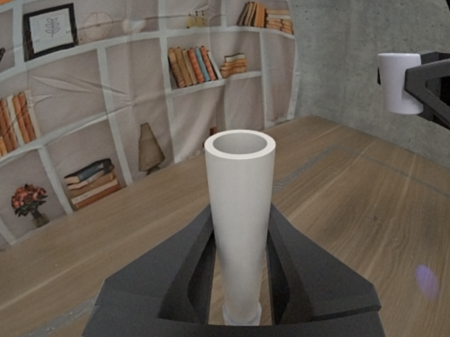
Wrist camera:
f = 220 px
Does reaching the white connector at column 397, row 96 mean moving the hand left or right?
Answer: right
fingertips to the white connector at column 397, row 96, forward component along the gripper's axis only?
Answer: 37 mm
